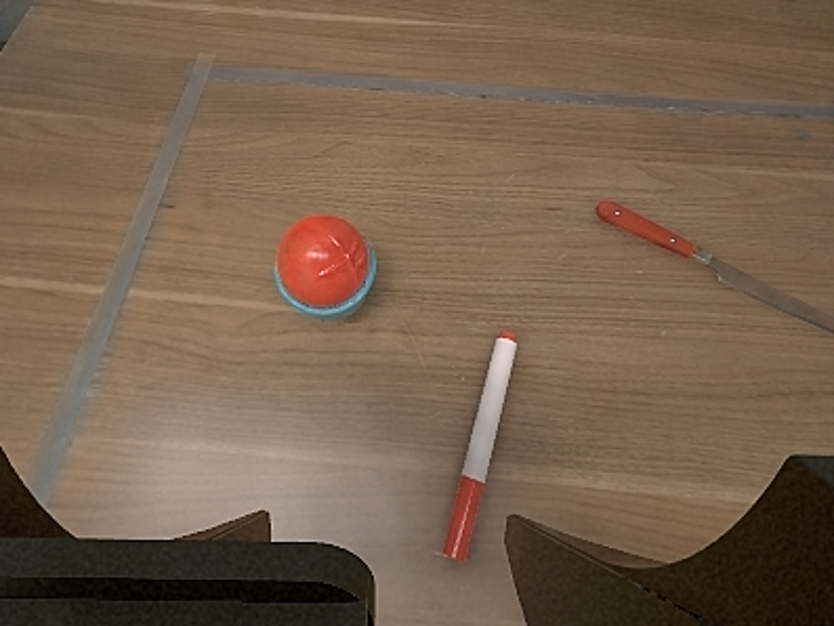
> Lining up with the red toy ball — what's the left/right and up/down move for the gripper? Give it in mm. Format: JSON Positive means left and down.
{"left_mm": 36, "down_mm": -21}
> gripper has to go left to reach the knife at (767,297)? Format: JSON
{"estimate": false}
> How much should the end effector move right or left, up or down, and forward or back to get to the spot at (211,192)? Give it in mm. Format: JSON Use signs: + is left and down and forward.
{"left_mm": 165, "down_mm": -46, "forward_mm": 295}
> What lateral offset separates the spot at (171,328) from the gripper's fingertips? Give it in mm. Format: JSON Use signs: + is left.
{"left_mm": 174}
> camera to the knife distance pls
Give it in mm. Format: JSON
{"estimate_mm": 369}
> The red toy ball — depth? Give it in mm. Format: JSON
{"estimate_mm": 291}
